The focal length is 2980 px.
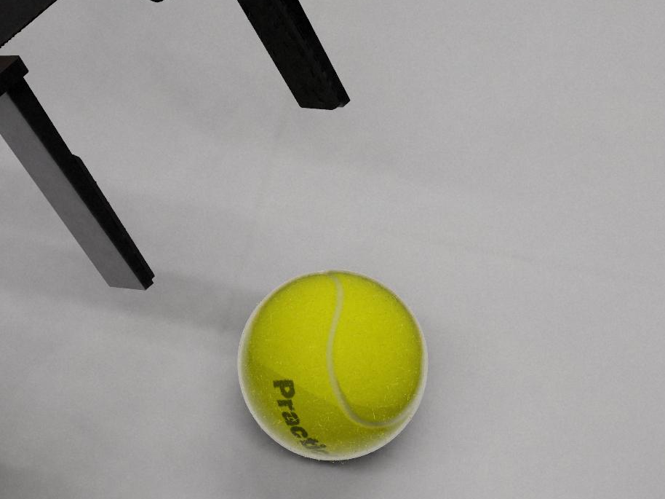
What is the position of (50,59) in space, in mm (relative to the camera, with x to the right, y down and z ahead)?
(-112, -75, 1184)

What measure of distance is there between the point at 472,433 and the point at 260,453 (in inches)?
3.08

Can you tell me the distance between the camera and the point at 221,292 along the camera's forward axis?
1.126 m

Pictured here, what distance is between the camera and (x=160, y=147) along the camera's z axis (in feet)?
3.814

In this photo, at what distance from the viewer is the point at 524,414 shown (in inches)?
43.37

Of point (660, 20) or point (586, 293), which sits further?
point (660, 20)

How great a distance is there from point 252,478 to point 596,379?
0.444 ft

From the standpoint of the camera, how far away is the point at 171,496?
1.076m

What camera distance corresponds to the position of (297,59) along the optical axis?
3.454 ft

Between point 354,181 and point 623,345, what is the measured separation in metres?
0.124

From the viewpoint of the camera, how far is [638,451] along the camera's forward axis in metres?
1.094

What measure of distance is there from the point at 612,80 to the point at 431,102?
7.3cm

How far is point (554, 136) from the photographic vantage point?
117.3cm

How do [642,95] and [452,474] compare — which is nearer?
[452,474]

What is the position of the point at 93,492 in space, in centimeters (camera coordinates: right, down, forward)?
(-8.6, 8.7, 107.6)

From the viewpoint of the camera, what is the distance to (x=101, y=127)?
1.167m

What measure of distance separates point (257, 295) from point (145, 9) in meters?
0.144

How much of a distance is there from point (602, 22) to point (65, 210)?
0.291 metres

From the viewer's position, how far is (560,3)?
47.66 inches

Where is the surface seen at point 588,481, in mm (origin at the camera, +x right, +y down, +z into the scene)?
(93, 85, 1086)

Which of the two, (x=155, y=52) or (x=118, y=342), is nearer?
(x=118, y=342)
